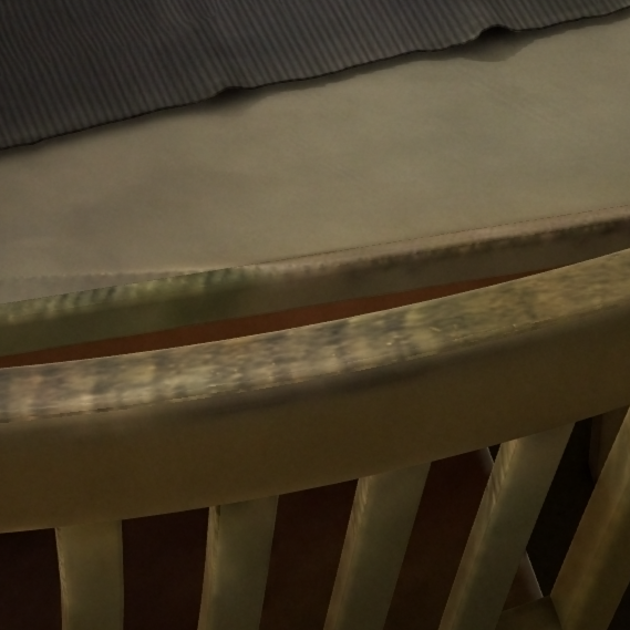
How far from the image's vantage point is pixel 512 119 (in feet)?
4.179

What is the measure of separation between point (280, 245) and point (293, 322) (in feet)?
0.257

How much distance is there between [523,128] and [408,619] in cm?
30.8

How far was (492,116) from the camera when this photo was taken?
4.181 ft

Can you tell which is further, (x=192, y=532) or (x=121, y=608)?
(x=192, y=532)

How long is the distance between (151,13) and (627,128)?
234mm

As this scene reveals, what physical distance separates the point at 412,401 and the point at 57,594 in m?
0.485

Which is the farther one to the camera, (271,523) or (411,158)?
(411,158)

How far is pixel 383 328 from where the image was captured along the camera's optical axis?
994 mm

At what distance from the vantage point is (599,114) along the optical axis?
1277 millimetres

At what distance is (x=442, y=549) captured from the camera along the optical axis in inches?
58.27

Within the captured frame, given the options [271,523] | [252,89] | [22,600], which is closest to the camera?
[271,523]

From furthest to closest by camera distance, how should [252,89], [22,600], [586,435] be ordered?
[586,435], [22,600], [252,89]

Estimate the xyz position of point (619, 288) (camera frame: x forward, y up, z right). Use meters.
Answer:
(1.010, 0.010, 0.112)

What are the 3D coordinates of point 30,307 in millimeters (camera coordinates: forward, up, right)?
(1185, 3, -123)

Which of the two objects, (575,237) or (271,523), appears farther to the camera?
(575,237)

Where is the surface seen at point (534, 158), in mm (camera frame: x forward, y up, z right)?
(1256, 72, 101)

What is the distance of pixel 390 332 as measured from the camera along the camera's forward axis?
3.255 feet

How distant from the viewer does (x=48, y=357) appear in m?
1.260

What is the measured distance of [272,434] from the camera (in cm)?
100.7

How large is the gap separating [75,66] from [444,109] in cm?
17.4

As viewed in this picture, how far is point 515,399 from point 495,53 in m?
0.305

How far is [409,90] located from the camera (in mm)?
1286
